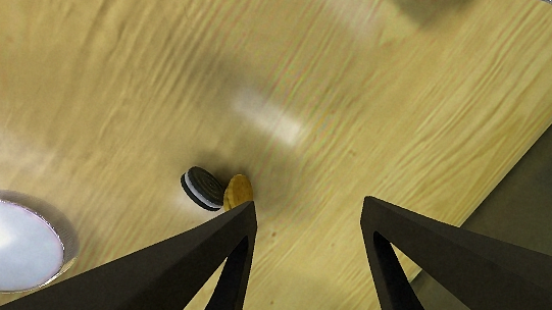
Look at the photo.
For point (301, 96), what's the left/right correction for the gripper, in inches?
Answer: left: 0.1 inches
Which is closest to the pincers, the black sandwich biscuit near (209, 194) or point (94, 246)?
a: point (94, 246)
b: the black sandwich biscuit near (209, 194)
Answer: b
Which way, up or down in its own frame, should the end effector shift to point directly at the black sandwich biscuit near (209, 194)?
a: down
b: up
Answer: a
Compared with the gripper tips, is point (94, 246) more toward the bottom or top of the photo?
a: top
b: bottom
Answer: b
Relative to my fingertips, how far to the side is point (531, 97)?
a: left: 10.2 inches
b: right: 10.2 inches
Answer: b
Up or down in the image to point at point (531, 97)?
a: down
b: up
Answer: b
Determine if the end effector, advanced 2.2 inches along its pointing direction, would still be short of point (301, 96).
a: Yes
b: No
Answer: a
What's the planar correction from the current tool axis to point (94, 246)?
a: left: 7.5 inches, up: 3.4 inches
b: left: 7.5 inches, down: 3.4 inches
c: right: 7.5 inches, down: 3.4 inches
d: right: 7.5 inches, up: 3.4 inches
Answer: b
